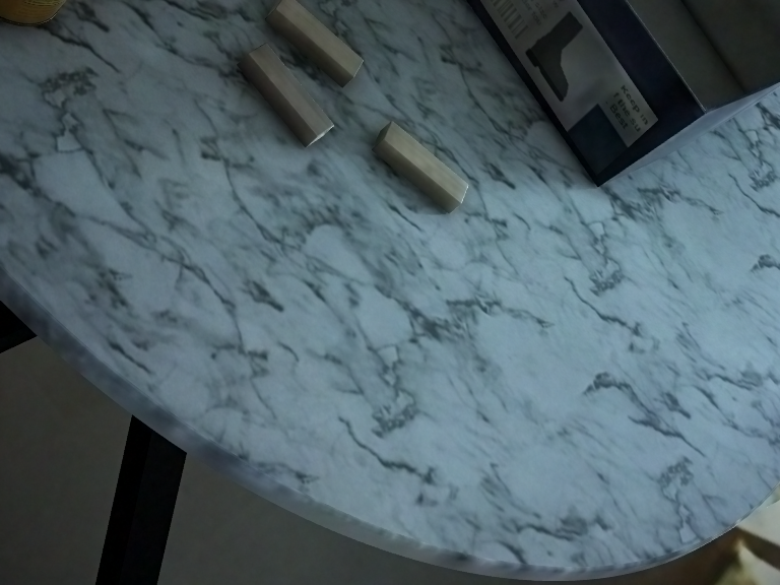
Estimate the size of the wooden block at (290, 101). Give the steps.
Actual size ≈ 7.7 cm
Endpoints: (249, 52), (320, 137)
Size in pixels = √((320 − 249)² + (137 − 52)²) = 111 px
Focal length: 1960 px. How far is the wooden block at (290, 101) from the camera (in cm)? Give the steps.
Distance = focal length × actual size / size in pixels = 1960 × 7.7 / 111 = 136.0 cm
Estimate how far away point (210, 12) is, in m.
1.383
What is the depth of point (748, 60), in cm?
179.5
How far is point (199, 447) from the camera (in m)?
1.178
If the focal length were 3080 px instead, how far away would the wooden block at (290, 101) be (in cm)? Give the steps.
Distance = focal length × actual size / size in pixels = 3080 × 7.7 / 111 = 213.7 cm
